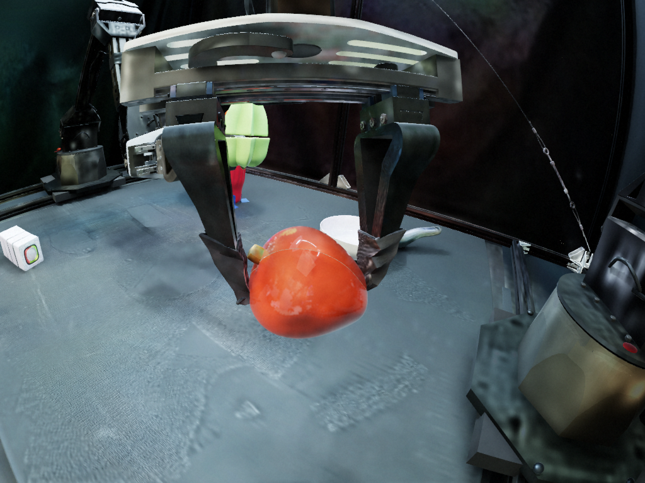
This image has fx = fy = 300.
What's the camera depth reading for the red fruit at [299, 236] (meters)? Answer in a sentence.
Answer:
I'd say 0.125 m.
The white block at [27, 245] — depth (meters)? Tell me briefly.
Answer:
0.265 m.
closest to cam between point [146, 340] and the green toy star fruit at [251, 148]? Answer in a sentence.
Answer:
The closer one is point [146, 340].
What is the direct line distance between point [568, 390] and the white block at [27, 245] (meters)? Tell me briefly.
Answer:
Best guess: 0.569 m.
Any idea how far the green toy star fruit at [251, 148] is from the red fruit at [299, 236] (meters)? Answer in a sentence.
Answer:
They're about 0.179 m apart.
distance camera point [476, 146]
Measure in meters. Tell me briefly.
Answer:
Around 0.541 m.
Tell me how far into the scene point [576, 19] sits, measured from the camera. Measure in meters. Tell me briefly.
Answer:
0.331 m.
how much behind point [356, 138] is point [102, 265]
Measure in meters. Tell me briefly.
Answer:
Approximately 0.160 m.
